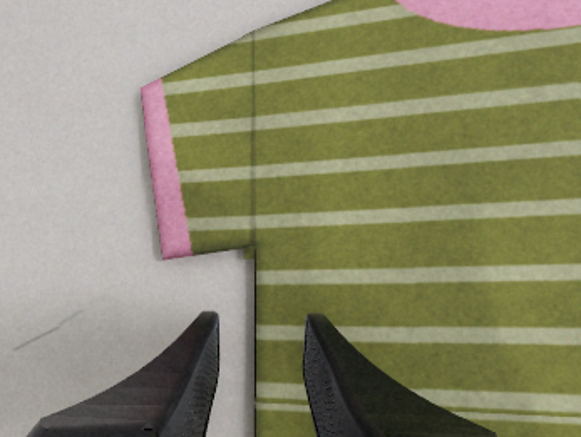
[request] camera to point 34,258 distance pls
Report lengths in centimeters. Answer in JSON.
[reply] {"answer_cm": 17.9}
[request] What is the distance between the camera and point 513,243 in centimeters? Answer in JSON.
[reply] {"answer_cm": 15.8}
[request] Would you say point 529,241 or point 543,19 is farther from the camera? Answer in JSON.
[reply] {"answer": "point 543,19"}
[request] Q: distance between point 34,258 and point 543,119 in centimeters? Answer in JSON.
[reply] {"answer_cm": 26.6}
